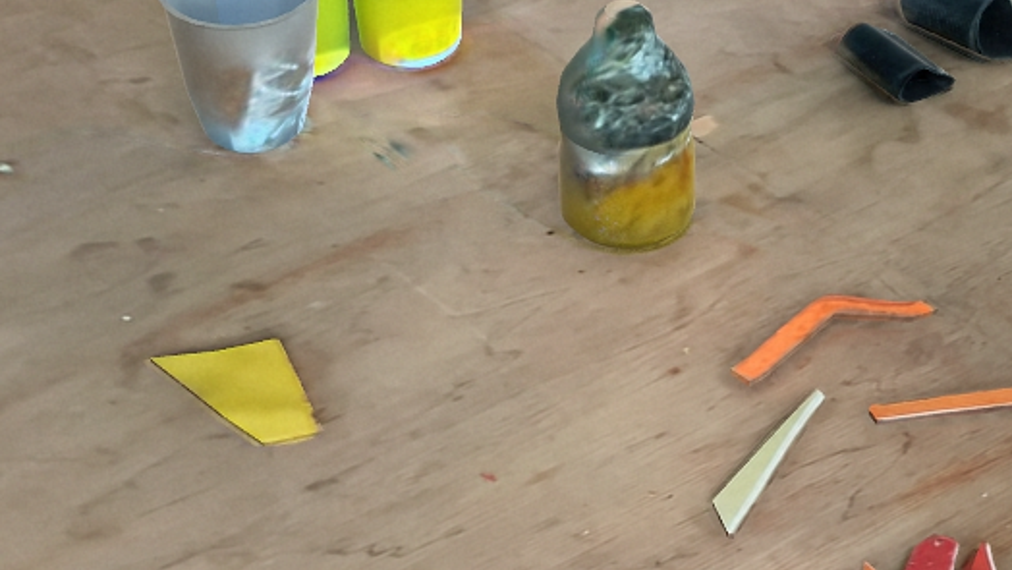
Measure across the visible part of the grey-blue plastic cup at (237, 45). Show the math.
Real size ≈ 6.3 cm
Endpoints: (173, 45), (316, 45)
Size in the image = 316 - 173 = 143 px
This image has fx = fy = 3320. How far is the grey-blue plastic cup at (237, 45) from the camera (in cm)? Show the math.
Depth = focal length * real size / size in the image = 3320 * 6.3 / 143 = 146.3 cm
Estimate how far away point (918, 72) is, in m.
1.563
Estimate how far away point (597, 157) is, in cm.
142.6
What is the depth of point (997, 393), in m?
1.375
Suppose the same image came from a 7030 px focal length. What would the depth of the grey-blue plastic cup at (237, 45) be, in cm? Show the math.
Depth = focal length * real size / size in the image = 7030 * 6.3 / 143 = 309.7 cm
